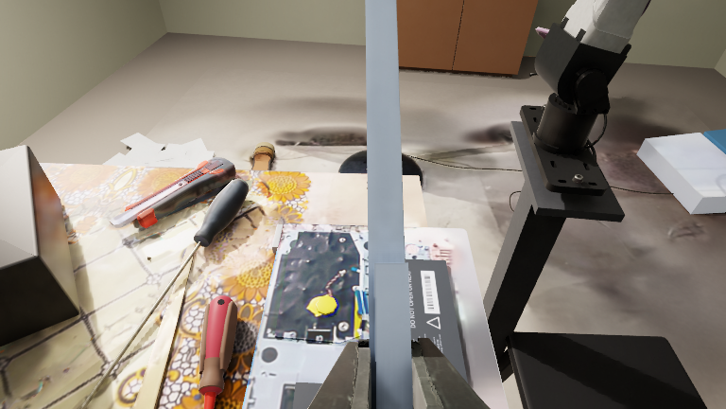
1. Would you say the long screwdriver at (215,222) lies more than 810 millimetres from where the camera is? True or false?
false
2. Checking: how far is the long screwdriver at (215,222) from the long flat strip at (168,323) (millimeters)? Digits only.
120
3. What's the length of the vector from the utility knife at (196,180) to the red screwdriver at (218,331) (millimeters)? Digits only.
236
4. Estimate how far from the lens the spot at (105,293) is. Report lengths in millimeters. Digits only.
425
5. How far is the spot at (316,350) located from the grey laptop back cover at (388,200) (millimeters)? Digits only.
307
